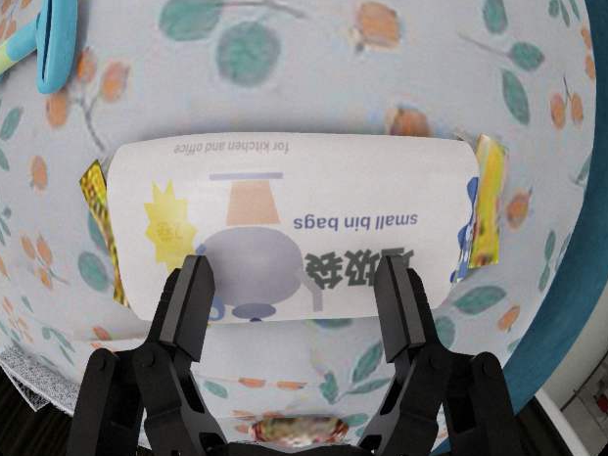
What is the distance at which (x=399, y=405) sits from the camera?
5.6 centimetres

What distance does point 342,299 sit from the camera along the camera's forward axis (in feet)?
0.37

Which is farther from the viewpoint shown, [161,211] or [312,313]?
[312,313]

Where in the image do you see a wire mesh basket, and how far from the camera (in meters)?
[52, 373], 0.183 meters

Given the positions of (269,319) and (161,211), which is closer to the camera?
(161,211)

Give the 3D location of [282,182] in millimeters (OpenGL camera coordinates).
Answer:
(-8, 16, -92)

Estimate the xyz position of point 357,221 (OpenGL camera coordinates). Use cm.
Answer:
(2.1, 0.2, -9.8)

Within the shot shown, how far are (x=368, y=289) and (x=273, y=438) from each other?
6.59 inches

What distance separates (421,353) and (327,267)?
0.170 ft

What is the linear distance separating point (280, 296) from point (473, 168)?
10.0 centimetres

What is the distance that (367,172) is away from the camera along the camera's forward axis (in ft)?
0.30

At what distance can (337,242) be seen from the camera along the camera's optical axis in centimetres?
10.2

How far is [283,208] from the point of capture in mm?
96

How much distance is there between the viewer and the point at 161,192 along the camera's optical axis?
91 mm

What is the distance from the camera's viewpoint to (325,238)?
101 millimetres

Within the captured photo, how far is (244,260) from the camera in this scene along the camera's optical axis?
0.344 feet

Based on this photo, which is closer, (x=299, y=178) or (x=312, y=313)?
(x=299, y=178)

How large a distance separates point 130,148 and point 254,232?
0.07m
